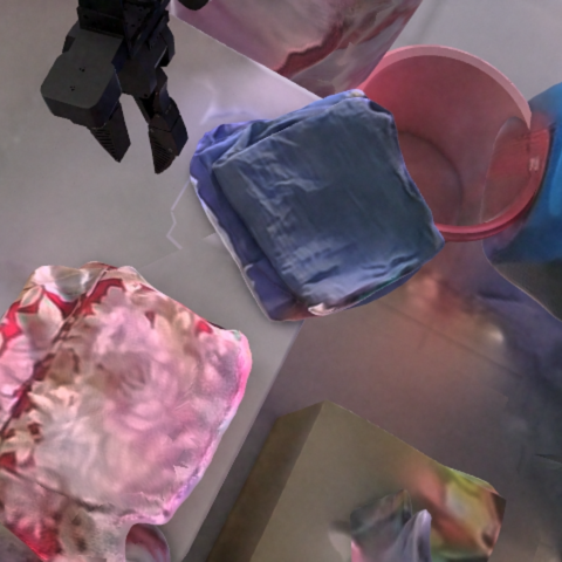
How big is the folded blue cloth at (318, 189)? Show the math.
Physical span ≈ 24.3 cm
Edges: (287, 115), (366, 304)
Span in pixels = √((366 - 287)² + (304 - 115)²) = 205 px
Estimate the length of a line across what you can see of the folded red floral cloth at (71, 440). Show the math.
Physical span ≈ 25.9 cm
Edges: (15, 535), (161, 292)
Span in pixels = √((161 - 15)² + (535 - 292)²) = 283 px
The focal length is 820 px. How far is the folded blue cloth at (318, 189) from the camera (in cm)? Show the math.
Distance = focal length · physical span / span in pixels = 820 · 24.3 / 205 = 97.2 cm
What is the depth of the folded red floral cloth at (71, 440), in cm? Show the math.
Distance = focal length · physical span / span in pixels = 820 · 25.9 / 283 = 75.0 cm
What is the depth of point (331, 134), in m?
0.962
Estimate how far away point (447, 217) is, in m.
1.857
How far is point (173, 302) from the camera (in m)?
0.833
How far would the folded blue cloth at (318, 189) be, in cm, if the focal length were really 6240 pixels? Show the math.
Distance = focal length · physical span / span in pixels = 6240 · 24.3 / 205 = 739.7 cm
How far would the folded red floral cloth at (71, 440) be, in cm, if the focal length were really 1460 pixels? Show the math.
Distance = focal length · physical span / span in pixels = 1460 · 25.9 / 283 = 133.6 cm
